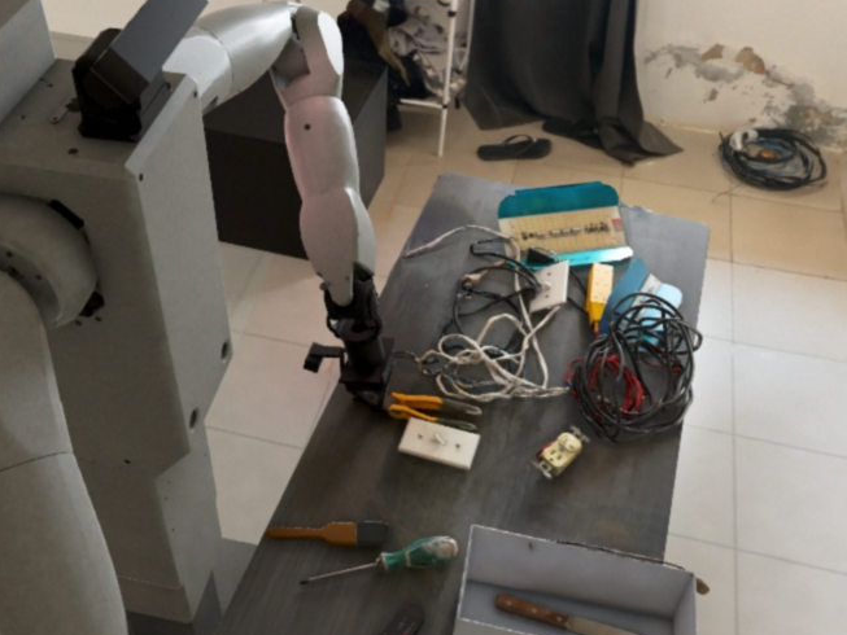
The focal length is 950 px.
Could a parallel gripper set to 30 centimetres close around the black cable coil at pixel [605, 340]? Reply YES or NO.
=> YES
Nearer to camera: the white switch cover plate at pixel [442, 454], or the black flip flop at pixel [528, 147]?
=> the white switch cover plate
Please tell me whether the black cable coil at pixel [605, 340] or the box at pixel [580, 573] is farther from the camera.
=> the black cable coil
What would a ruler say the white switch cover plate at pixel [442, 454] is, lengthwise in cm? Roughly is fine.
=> ~11 centimetres
